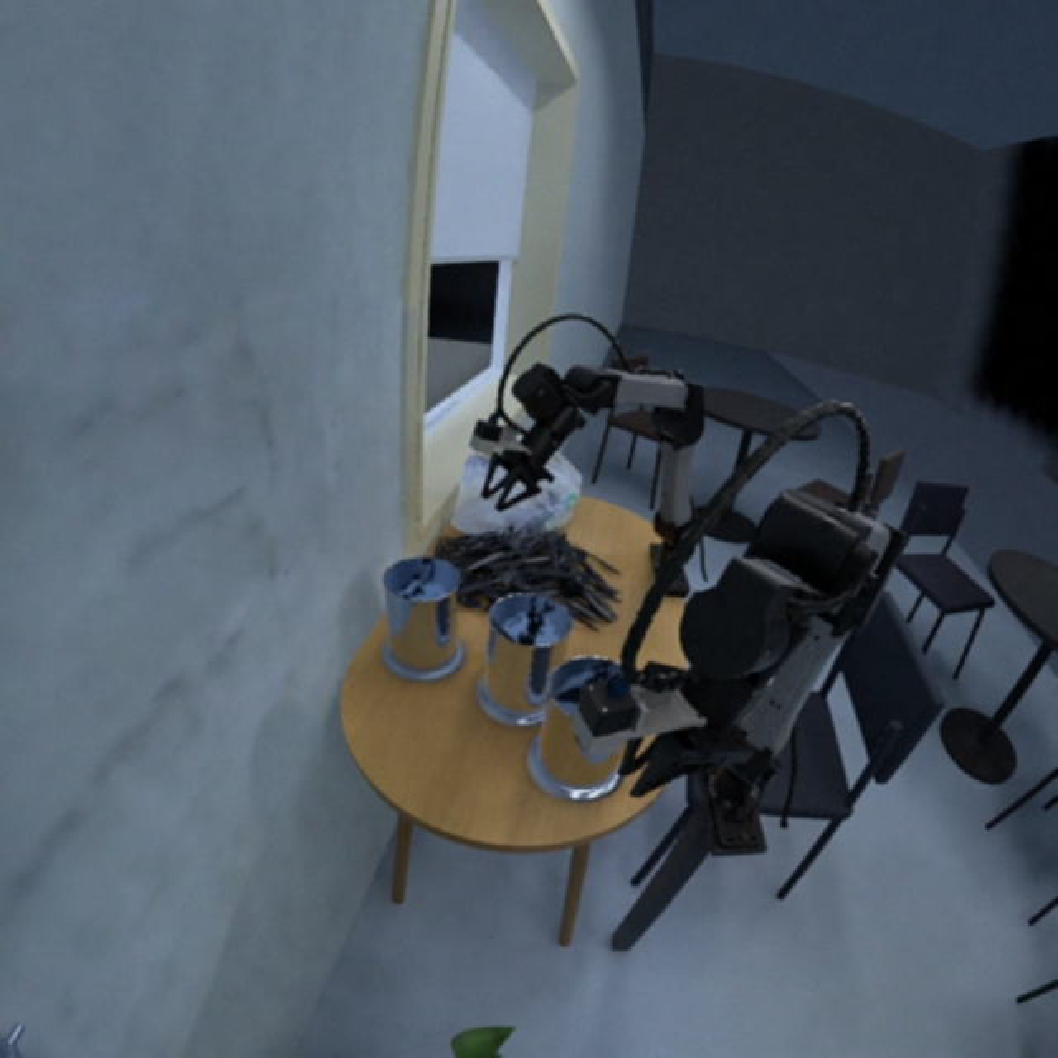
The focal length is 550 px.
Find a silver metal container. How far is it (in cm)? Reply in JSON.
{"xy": [409, 650], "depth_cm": 88.3}
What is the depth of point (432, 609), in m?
0.843
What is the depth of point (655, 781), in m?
0.419
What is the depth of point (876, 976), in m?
0.923
